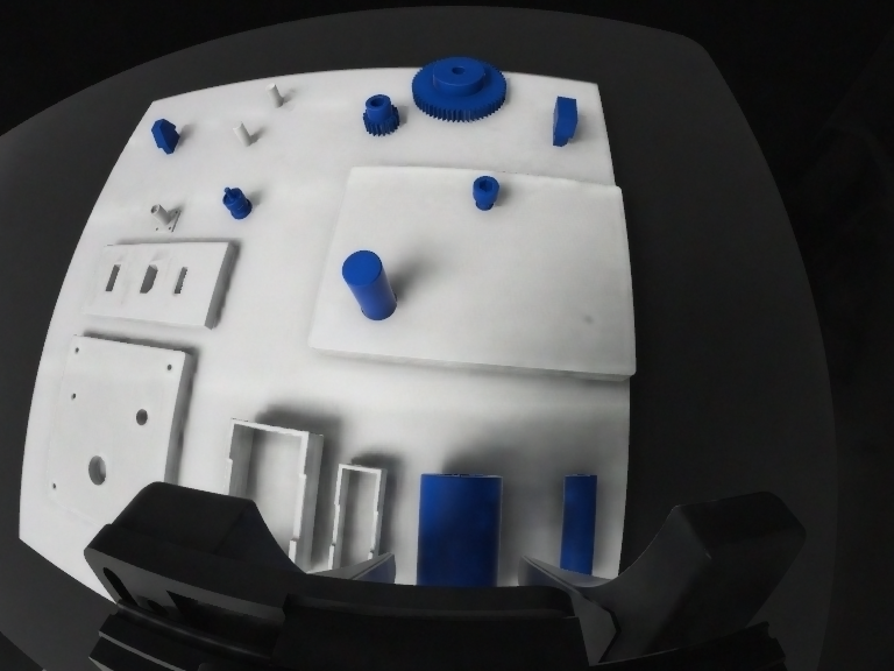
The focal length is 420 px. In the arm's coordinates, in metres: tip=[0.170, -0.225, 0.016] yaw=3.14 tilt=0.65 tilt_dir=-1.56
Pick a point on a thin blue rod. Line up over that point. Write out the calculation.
Thin blue rod: pixel (577, 548)
Spot straight below the gripper: (457, 551)
Error right in the image ≈ 0.050 m
Error up in the image ≈ 0.004 m
Image right, in the arm's axes = (cos(yaw), sin(yaw)) = (cos(3.14), sin(3.14)) = (-1.000, 0.002)
Image up, in the arm's axes = (-sin(yaw), cos(yaw)) = (-0.002, -1.000)
Move = error right × image right + error up × image up = 0.050 × (-1.000, 0.002) + 0.004 × (-0.002, -1.000) = (-0.050, -0.004) m
Target = tip + move = (0.170, -0.225) + (-0.050, -0.004) = (0.120, -0.229) m
Distance to move = √((-0.050)² + (-0.004)²) = 0.050 m
Already lined up (within 0.02 m)? 0.050 ≥ 0.02, so no
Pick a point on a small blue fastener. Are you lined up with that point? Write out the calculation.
Small blue fastener: pixel (481, 189)
Spot straight below the gripper: (457, 551)
Error right in the image ≈ 0.009 m
Error up in the image ≈ 0.164 m
Image right, in the arm's axes = (cos(yaw), sin(yaw)) = (cos(3.14), sin(3.14)) = (-1.000, 0.002)
Image up, in the arm's axes = (-sin(yaw), cos(yaw)) = (-0.002, -1.000)
Move = error right × image right + error up × image up = 0.009 × (-1.000, 0.002) + 0.164 × (-0.002, -1.000) = (-0.009, -0.164) m
Target = tip + move = (0.170, -0.225) + (-0.009, -0.164) = (0.161, -0.389) m
Distance to move = √((-0.009)² + (-0.164)²) = 0.164 m
Lined up (within 0.02 m)? 0.164 ≥ 0.02, so no
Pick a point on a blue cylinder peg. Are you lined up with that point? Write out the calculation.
Blue cylinder peg: pixel (363, 284)
Spot straight below the gripper: (457, 551)
Error right in the image ≈ -0.036 m
Error up in the image ≈ 0.104 m
Image right, in the arm's axes = (cos(yaw), sin(yaw)) = (cos(3.14), sin(3.14)) = (-1.000, 0.002)
Image up, in the arm's axes = (-sin(yaw), cos(yaw)) = (-0.002, -1.000)
Move = error right × image right + error up × image up = -0.036 × (-1.000, 0.002) + 0.104 × (-0.002, -1.000) = (0.036, -0.104) m
Target = tip + move = (0.170, -0.225) + (0.036, -0.104) = (0.206, -0.329) m
Distance to move = √(0.036² + (-0.104)²) = 0.110 m
Lined up (within 0.02 m)? 0.110 ≥ 0.02, so no
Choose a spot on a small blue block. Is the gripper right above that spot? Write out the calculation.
Small blue block: pixel (565, 110)
Spot straight below the gripper: (457, 551)
Error right in the image ≈ 0.060 m
Error up in the image ≈ 0.229 m
Image right, in the arm's axes = (cos(yaw), sin(yaw)) = (cos(3.14), sin(3.14)) = (-1.000, 0.002)
Image up, in the arm's axes = (-sin(yaw), cos(yaw)) = (-0.002, -1.000)
Move = error right × image right + error up × image up = 0.060 × (-1.000, 0.002) + 0.229 × (-0.002, -1.000) = (-0.060, -0.229) m
Target = tip + move = (0.170, -0.225) + (-0.060, -0.229) = (0.110, -0.454) m
Distance to move = √((-0.060)² + (-0.229)²) = 0.237 m
Lined up (within 0.02 m)? 0.237 ≥ 0.02, so no
